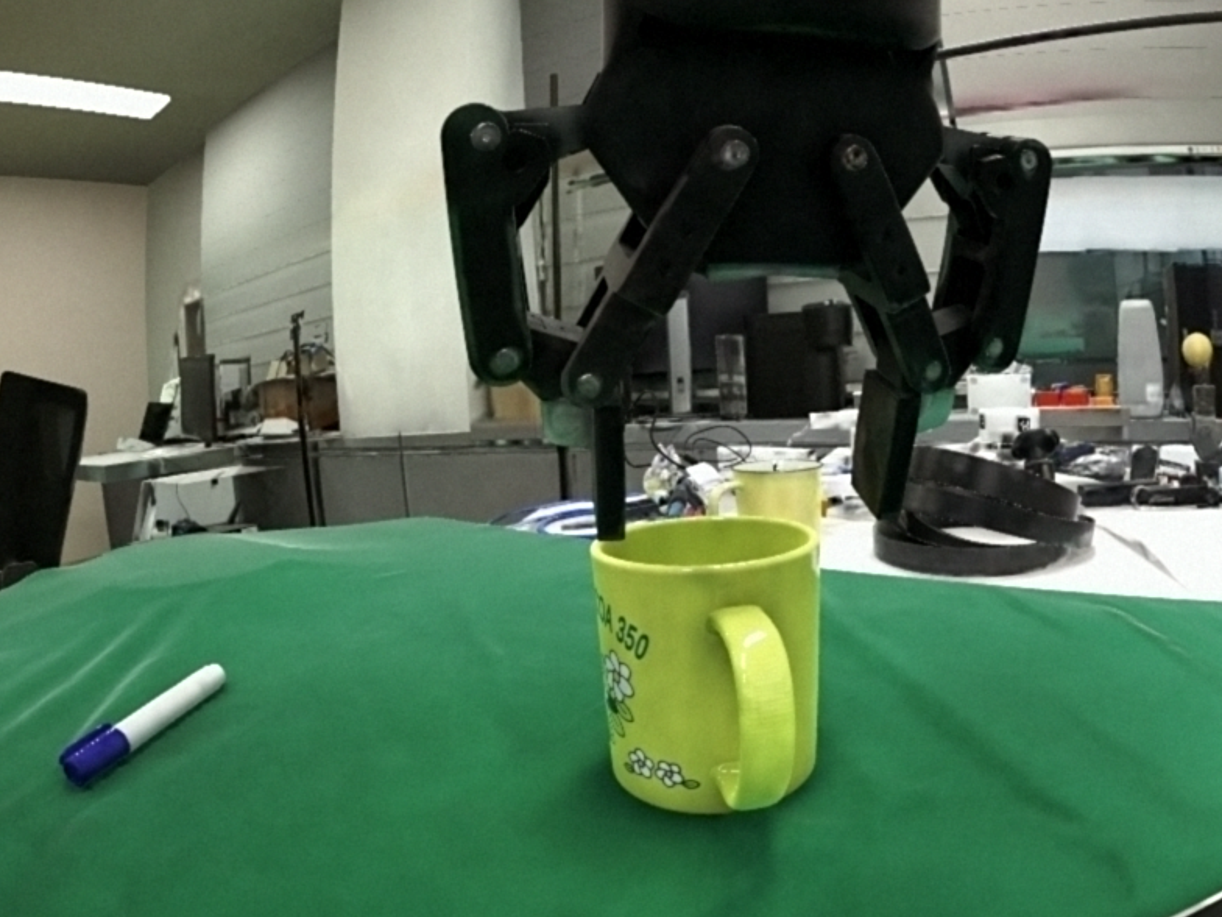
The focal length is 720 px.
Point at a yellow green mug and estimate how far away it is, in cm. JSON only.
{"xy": [700, 582], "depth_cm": 22.5}
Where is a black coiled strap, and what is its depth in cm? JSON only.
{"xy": [897, 551], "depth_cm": 62.1}
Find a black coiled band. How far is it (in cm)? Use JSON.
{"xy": [951, 507], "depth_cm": 58.5}
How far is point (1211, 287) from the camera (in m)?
1.269
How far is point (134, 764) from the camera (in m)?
0.249
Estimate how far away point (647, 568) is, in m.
0.230
